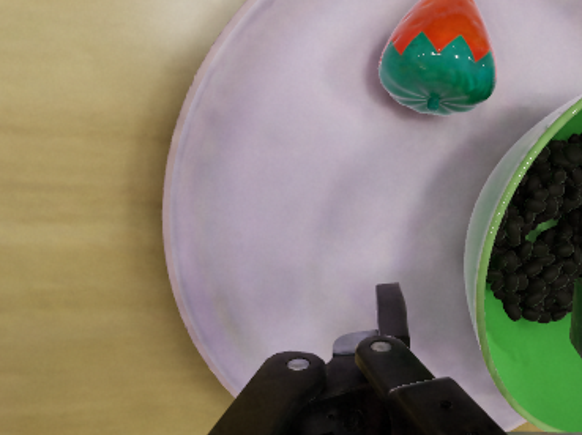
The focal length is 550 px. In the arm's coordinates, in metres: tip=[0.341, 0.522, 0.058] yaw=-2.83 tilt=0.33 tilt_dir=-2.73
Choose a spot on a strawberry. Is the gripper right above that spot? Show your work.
Strawberry: pixel (434, 74)
Going straight down, the gripper lands at: (380, 230)
Error right in the image ~ 0.008 m
Error up in the image ~ 0.069 m
Image right, in the arm's axes = (cos(yaw), sin(yaw)) = (cos(-2.83), sin(-2.83)) = (-0.952, -0.307)
Image up, in the arm's axes = (-sin(yaw), cos(yaw)) = (0.307, -0.952)
Move = error right * image right + error up * image up = 0.008 * (-0.952, -0.307) + 0.069 * (0.307, -0.952) = (0.014, -0.068) m
New position = tip + move = (0.341, 0.522) + (0.014, -0.068) = (0.355, 0.454) m
Distance to move = sqrt(0.014**2 + (-0.068)**2) = 0.069 m
Lined up (within 0.02 m)? 0.069 >= 0.02, so no
